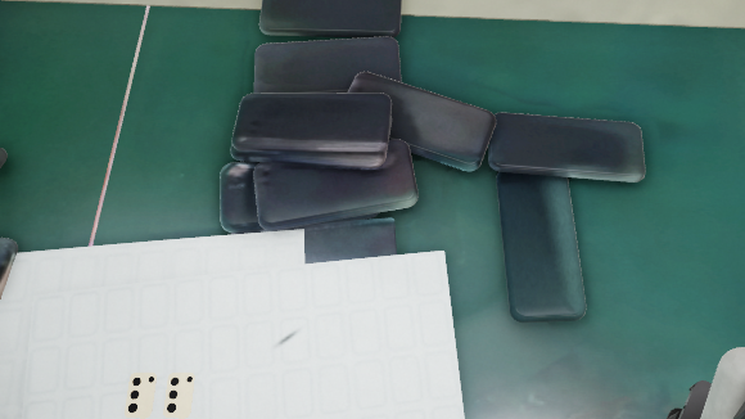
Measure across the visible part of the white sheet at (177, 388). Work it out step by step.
Real size ~ 29.4 cm
Opposite edges: (23, 407), (457, 355)
Size in pixels = sqrt((457 - 23)**2 + (407 - 355)**2) = 437 px
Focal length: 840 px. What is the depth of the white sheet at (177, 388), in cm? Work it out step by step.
Depth = focal length * real size / size in pixels = 840 * 29.4 / 437 = 56.5 cm
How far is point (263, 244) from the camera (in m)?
0.62
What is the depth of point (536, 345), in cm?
58.7
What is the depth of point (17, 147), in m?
0.66
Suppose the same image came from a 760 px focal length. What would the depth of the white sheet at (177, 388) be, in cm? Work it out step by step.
Depth = focal length * real size / size in pixels = 760 * 29.4 / 437 = 51.1 cm
